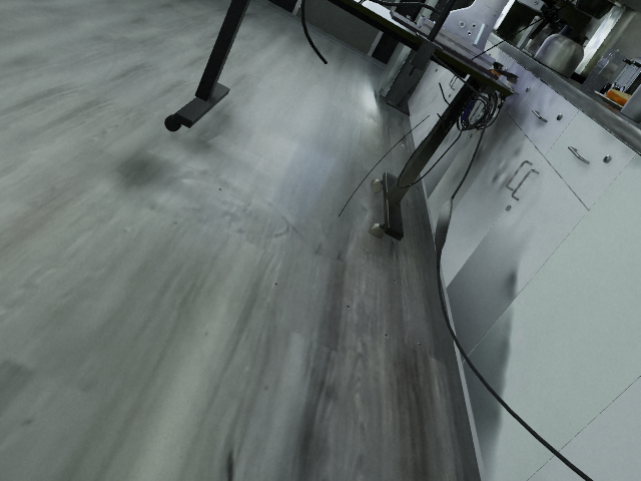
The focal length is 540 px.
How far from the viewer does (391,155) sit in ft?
10.792

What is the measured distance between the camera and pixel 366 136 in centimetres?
337.3

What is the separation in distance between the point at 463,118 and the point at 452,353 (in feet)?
2.963

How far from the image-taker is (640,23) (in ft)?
7.231

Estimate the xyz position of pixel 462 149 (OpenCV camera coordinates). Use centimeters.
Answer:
(65.0, -41.6, 245.6)

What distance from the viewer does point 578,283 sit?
1.218 meters

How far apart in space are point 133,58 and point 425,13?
2407 mm

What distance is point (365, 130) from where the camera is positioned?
347.4 centimetres

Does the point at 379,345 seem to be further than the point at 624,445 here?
Yes

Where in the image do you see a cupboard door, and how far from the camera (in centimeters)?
[529, 214], 158.0 centimeters

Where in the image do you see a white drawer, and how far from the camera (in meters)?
[548,118], 1.754 meters

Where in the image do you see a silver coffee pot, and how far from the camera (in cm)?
(555, 57), 208.8 cm

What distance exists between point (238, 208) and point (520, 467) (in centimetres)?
120.2

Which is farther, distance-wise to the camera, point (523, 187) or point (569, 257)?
point (523, 187)

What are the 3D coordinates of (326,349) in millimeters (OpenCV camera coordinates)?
(15, 302, 1488)

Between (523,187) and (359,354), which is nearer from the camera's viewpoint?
(359,354)

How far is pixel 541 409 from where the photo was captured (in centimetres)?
114.2

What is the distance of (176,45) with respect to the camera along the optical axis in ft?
10.135

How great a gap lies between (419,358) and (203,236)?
0.766 meters

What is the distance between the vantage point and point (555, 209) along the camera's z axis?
1455mm
